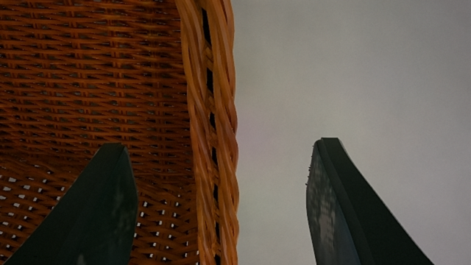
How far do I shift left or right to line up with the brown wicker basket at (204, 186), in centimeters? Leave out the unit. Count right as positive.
-0.6

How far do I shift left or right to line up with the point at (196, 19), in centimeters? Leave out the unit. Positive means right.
-0.6

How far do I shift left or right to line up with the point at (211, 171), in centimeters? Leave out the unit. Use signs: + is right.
-0.3

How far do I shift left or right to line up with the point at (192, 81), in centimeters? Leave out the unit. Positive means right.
-0.8

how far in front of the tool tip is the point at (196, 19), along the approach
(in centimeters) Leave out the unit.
2.8

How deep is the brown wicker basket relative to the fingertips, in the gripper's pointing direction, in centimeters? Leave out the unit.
1.3

